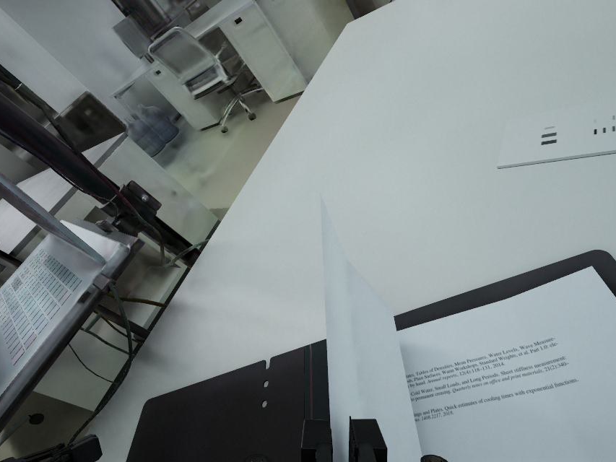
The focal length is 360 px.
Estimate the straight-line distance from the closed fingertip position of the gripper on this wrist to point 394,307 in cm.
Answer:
21.8

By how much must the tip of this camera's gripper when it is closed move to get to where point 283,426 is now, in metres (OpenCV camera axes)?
(-0.032, 0.102, 0.193)

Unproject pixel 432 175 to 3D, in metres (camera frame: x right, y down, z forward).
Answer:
(0.143, -0.064, 0.409)

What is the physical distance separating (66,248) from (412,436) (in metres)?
0.56

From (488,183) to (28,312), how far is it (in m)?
0.58

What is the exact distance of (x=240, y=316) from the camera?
0.45 m

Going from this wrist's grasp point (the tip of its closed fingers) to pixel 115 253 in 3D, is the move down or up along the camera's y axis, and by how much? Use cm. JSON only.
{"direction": "up", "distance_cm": 4.3}

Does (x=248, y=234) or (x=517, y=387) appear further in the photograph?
(x=248, y=234)

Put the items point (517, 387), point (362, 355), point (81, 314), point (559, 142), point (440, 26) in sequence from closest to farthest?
point (362, 355) → point (517, 387) → point (559, 142) → point (81, 314) → point (440, 26)

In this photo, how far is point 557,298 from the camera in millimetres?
244

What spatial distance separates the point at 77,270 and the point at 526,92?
0.59 meters

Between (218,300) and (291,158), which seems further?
(291,158)

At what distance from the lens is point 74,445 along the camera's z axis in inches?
11.61

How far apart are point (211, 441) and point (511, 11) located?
2.278 ft

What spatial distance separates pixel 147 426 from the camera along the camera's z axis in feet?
1.35

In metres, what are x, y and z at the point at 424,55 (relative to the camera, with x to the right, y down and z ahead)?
(0.198, -0.298, 0.603)

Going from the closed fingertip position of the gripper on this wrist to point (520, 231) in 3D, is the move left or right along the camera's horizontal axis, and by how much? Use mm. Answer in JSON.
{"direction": "right", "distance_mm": 173}

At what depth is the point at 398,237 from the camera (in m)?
0.38

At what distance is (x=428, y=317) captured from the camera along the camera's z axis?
30.1 cm

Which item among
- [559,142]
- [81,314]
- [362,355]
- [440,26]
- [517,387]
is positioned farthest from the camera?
[440,26]

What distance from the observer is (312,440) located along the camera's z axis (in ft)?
0.34

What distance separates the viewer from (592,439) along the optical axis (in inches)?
7.61

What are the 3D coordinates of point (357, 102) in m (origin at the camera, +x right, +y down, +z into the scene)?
(0.088, -0.229, 0.634)

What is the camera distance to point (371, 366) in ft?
0.64

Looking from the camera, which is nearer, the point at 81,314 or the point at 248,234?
the point at 81,314

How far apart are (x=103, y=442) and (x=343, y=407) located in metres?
0.45

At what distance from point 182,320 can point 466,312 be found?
1.276 feet
